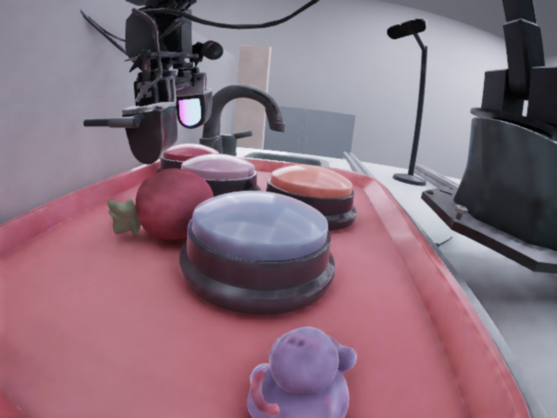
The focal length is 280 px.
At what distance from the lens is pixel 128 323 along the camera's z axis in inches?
3.97

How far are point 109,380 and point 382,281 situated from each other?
0.485 feet

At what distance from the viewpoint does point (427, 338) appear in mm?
106

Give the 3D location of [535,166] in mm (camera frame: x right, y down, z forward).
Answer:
(160, -26, 117)

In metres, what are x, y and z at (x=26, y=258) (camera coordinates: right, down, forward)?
(-0.165, 0.032, 0.124)

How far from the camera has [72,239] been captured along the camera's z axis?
0.16m

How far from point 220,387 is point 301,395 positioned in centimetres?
3.4

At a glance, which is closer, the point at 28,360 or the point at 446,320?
the point at 28,360

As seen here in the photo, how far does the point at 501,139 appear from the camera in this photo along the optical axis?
0.450ft

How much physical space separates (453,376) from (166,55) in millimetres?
233

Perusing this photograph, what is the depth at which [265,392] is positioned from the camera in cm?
6.5

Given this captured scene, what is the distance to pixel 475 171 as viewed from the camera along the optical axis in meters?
0.16

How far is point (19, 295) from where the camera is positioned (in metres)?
0.09

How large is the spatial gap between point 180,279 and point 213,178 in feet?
0.37

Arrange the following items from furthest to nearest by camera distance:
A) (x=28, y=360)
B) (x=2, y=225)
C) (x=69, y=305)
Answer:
(x=2, y=225) > (x=69, y=305) > (x=28, y=360)

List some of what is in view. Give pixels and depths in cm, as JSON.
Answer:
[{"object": "red plush vegetable", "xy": [170, 203], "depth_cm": 15.6}, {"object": "blue button", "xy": [245, 264], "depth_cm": 11.3}]

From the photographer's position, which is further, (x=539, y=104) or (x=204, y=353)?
(x=539, y=104)

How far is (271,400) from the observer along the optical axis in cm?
6.3
